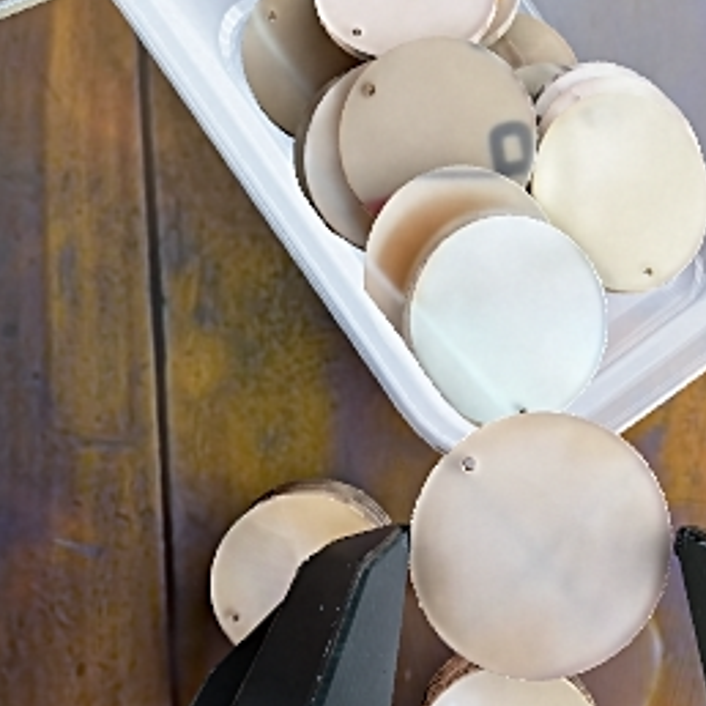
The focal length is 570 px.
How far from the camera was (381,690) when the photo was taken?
70 millimetres

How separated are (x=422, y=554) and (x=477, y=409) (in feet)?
0.19

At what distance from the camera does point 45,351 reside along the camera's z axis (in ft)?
0.66

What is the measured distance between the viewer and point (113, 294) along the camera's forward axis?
20.2 cm

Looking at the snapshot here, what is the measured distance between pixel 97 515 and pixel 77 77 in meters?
0.12

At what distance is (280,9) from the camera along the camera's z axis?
21.0 cm

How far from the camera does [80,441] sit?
0.19m

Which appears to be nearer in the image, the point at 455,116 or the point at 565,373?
the point at 565,373

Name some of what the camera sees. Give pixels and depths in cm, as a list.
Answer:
- pale disc (518,288): 14.1 cm

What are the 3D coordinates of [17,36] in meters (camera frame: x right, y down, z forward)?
(-0.082, -0.075, 0.230)

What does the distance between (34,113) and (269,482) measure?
0.400 feet

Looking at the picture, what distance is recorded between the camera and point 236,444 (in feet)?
0.59

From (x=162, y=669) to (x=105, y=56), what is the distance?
175 millimetres

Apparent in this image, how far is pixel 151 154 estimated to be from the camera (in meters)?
0.21

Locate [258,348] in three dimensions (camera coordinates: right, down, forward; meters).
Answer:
(-0.023, 0.005, 0.188)

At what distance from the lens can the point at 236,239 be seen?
199mm
